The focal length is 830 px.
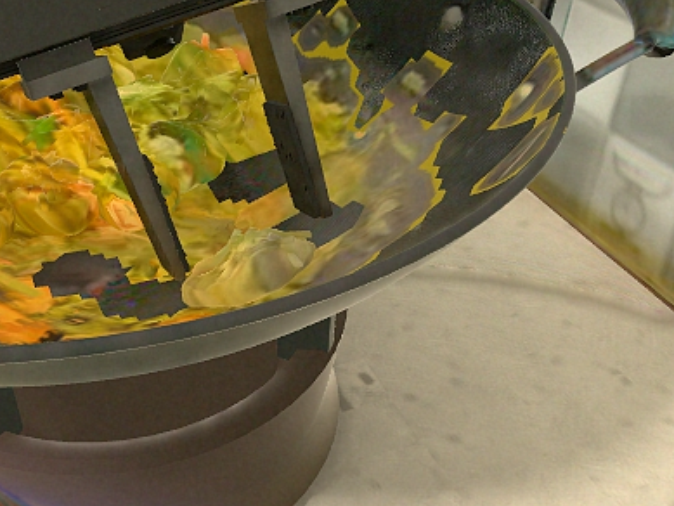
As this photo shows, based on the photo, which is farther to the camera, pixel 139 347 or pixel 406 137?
pixel 406 137

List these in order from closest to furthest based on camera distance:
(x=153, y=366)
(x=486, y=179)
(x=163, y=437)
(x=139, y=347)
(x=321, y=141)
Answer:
(x=139, y=347), (x=153, y=366), (x=486, y=179), (x=163, y=437), (x=321, y=141)

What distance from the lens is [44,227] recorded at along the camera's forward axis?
0.364 metres

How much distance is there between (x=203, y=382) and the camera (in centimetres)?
40.0

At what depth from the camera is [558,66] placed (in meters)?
0.311

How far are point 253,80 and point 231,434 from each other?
191 mm

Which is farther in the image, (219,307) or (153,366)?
(219,307)

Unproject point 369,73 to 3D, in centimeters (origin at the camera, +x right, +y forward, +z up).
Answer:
(1.6, 41.5, 8.9)

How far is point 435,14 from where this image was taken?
403 mm

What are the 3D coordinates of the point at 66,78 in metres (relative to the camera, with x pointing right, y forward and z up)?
(-0.085, 0.256, 0.055)

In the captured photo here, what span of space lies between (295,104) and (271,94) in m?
0.017

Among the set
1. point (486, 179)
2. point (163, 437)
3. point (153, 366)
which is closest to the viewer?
point (153, 366)

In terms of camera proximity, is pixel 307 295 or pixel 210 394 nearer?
pixel 307 295

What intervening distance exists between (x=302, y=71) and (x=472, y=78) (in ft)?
0.348

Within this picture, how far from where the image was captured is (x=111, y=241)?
373 millimetres

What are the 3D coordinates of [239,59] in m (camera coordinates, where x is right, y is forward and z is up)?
(-0.053, 0.448, 0.105)

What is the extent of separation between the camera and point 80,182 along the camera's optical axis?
377 millimetres

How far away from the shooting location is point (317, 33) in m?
0.441

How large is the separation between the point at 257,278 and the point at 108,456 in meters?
0.093

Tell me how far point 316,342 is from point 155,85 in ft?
0.543

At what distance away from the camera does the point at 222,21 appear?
460 mm

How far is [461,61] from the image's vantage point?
37.7 centimetres

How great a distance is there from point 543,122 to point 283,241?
9.9 centimetres
